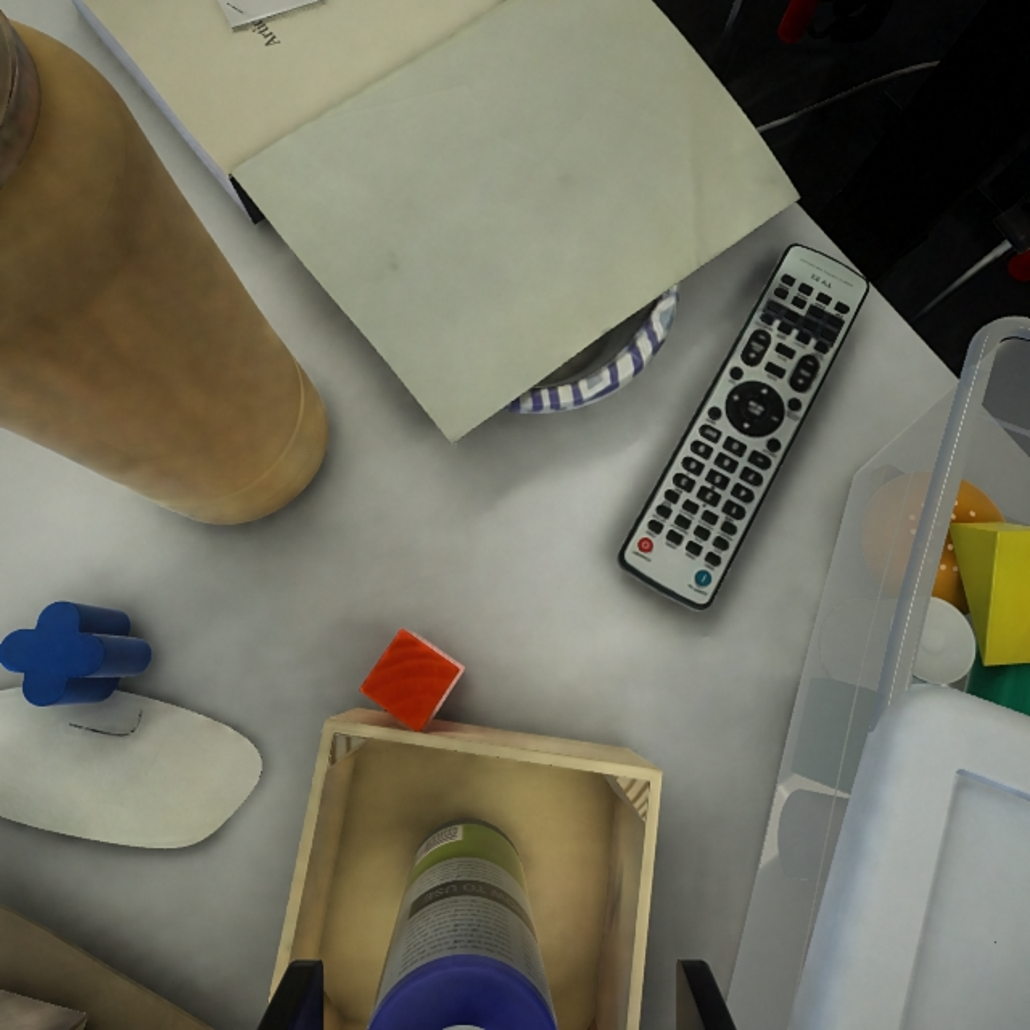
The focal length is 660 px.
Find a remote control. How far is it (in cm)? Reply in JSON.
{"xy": [734, 424], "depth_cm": 32.8}
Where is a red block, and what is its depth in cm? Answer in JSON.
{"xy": [403, 668], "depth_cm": 25.9}
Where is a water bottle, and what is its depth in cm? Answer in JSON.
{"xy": [124, 361], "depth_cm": 17.5}
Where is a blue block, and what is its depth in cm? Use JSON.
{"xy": [89, 665], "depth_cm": 27.3}
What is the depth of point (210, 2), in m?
0.35
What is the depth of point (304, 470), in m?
0.32
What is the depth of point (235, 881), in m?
0.29
